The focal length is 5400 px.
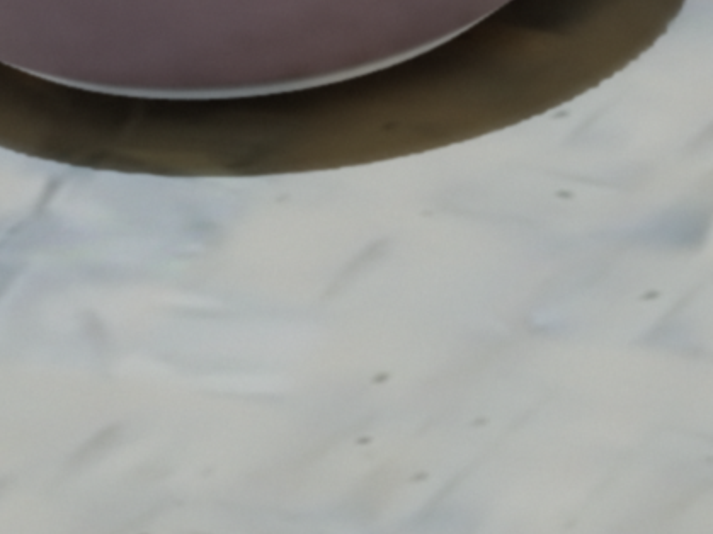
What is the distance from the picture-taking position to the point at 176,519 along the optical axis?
62.8cm

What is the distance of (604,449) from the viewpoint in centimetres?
63.4

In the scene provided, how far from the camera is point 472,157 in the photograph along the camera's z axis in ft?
2.295

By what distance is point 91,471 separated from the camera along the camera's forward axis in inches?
25.16

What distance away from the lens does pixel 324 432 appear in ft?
2.108

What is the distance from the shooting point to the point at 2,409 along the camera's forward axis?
2.144 ft

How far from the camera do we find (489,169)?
69.6 centimetres

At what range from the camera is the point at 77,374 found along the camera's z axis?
25.95 inches
